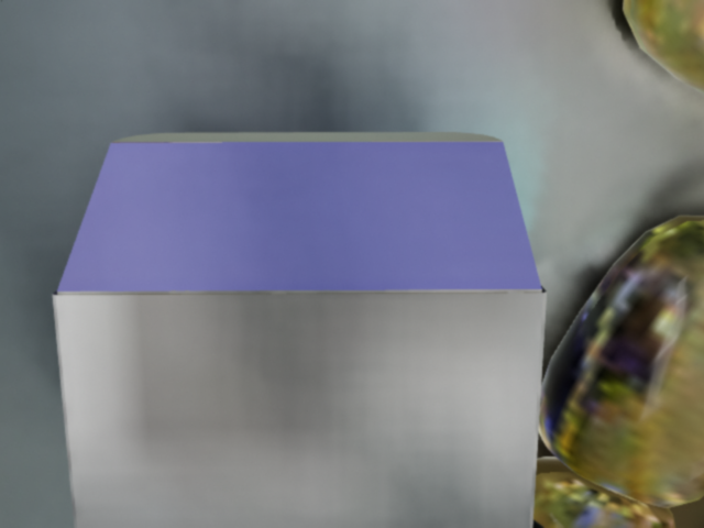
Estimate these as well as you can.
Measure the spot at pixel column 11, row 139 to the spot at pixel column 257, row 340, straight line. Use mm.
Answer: Approximately 95mm
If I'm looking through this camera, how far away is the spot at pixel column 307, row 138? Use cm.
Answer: Approximately 10.9cm
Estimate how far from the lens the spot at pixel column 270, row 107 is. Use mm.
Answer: Approximately 156mm
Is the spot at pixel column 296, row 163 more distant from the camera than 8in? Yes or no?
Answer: No
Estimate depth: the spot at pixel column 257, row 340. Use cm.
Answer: Approximately 8.5cm
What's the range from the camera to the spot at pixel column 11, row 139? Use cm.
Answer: Approximately 15.5cm
